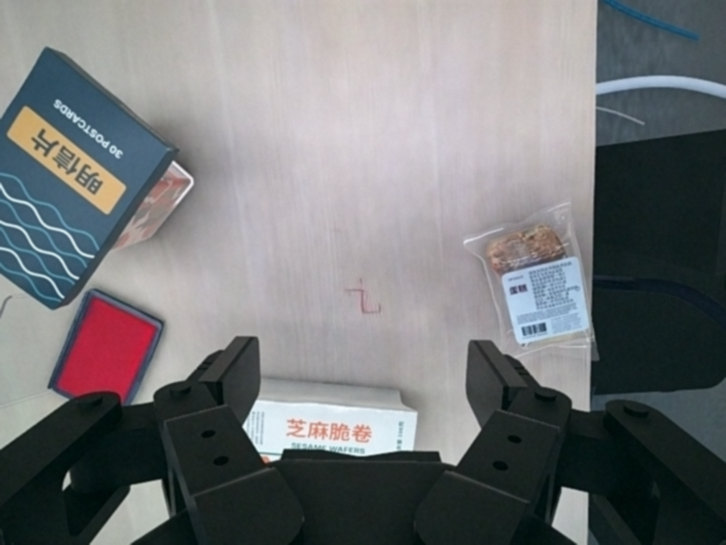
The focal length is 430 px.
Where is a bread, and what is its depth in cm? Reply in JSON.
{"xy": [527, 316], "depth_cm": 38.3}
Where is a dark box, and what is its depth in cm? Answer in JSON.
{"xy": [58, 242], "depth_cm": 29.2}
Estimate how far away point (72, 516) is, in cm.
9.1
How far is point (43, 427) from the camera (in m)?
0.089
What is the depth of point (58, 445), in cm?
8.3
